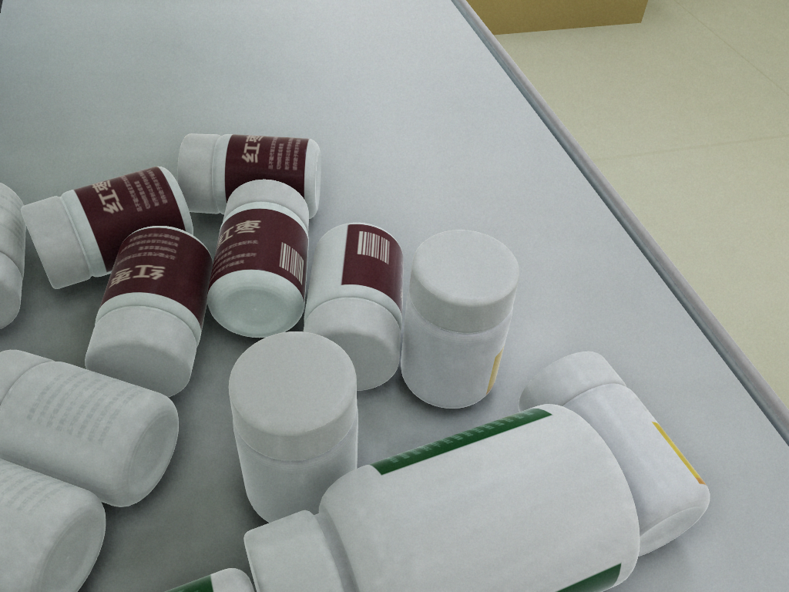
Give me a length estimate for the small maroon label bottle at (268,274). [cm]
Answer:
The physical length of the small maroon label bottle at (268,274) comes to roughly 4.9 centimeters.
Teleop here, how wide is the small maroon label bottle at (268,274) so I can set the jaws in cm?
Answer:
Width-wise, the small maroon label bottle at (268,274) comes in at 3.2 centimeters.
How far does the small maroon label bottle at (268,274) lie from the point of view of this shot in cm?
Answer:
In this image, the depth of the small maroon label bottle at (268,274) is roughly 23.4 centimeters.
